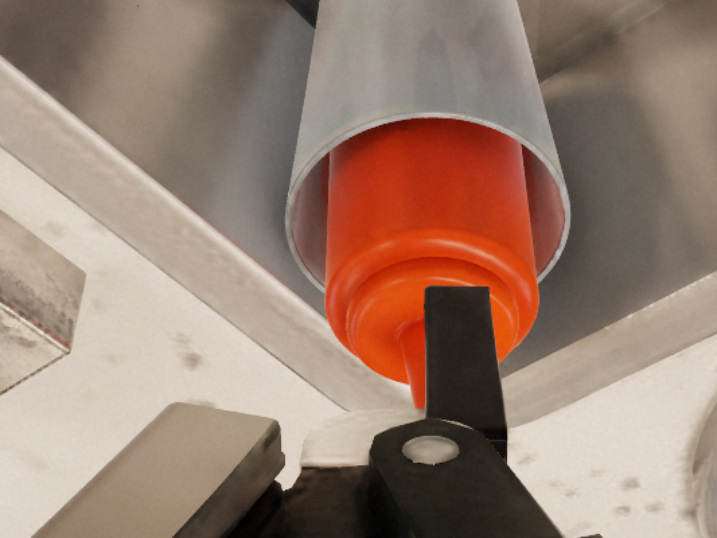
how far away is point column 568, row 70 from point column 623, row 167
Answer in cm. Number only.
3.2
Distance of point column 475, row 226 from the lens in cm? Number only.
22.4
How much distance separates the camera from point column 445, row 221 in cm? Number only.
22.3
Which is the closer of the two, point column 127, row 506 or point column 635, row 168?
point column 127, row 506
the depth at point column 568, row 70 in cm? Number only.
30.0
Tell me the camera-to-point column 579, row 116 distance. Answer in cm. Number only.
29.2
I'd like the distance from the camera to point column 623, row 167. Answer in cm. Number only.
27.8
